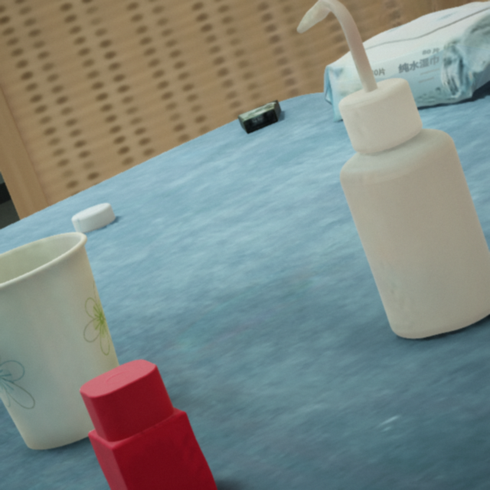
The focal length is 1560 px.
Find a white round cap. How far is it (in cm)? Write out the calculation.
Pixel: (83, 226)
Endpoints: (73, 225), (113, 211)
Apparent span = sqrt((113 - 73)**2 + (225 - 211)**2) = 42 px
Real span ~ 3.2 cm
Depth = focal length * real span / apparent span = 1560 * 3.2 / 42 = 118.9 cm
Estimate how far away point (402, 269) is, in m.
0.675
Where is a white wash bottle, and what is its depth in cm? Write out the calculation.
Pixel: (426, 252)
Endpoints: (392, 147), (455, 329)
Apparent span = sqrt((455 - 392)**2 + (329 - 147)**2) = 193 px
Real span ~ 8.4 cm
Depth = focal length * real span / apparent span = 1560 * 8.4 / 193 = 67.9 cm
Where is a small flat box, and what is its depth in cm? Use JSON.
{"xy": [262, 117], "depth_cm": 136.6}
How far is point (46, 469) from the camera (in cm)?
70.0
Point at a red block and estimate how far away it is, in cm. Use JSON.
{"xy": [153, 459], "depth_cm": 58.2}
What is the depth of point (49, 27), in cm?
158.2
